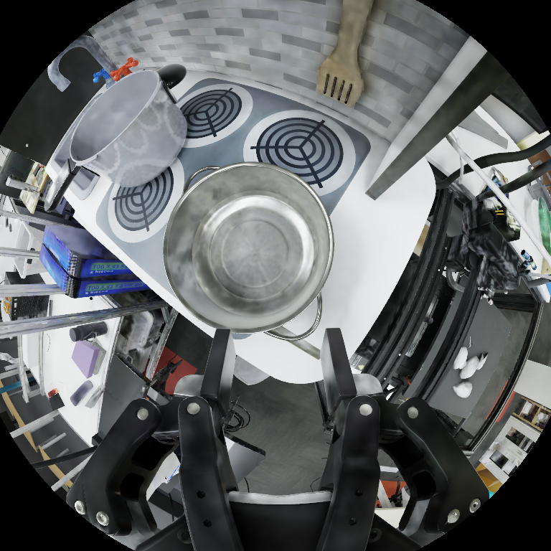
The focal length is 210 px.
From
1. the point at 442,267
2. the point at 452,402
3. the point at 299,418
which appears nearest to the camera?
the point at 442,267

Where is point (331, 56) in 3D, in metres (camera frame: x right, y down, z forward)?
(0.049, -0.190, 0.110)

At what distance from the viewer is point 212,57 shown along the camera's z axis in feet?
0.558

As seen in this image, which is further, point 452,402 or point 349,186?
point 452,402

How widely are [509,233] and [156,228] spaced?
17.47 inches

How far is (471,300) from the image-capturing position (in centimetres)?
18.4

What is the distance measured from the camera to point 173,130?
0.162 m

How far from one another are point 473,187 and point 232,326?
40.8cm

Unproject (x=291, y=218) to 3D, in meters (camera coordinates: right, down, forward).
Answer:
(0.015, -0.052, 0.189)

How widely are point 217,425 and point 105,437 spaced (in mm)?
44

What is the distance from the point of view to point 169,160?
185 mm

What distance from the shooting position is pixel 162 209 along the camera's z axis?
198 millimetres

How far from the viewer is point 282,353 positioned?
0.188 m

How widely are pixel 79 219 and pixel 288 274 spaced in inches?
49.85

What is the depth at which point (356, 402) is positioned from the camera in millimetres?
61

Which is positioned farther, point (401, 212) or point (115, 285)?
point (115, 285)

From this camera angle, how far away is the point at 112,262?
0.851 m

